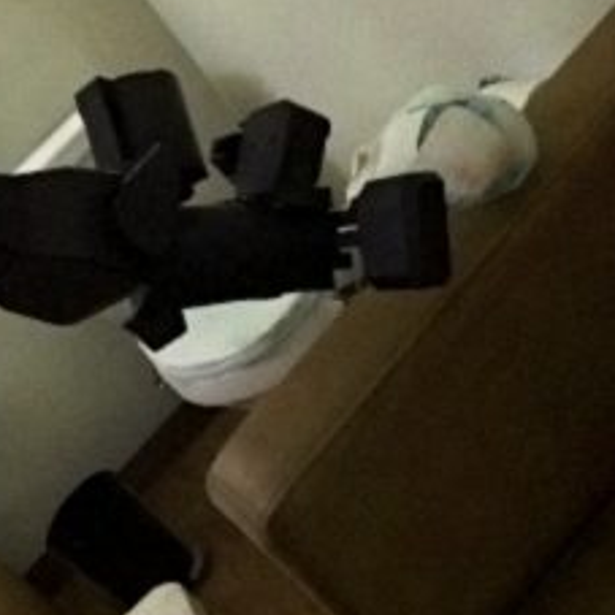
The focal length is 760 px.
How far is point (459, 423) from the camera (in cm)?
54.7
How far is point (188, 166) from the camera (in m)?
0.41
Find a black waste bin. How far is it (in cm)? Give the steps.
Pixel: (109, 521)
Opposite edges: (97, 585), (154, 513)
Span in the image = sqrt((154 - 97)^2 + (585 - 513)^2) = 92 px
True span: about 18.0 cm
Distance = focal length * true span / span in the image = 760 * 18.0 / 92 = 148.7 cm
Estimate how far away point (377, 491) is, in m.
0.53
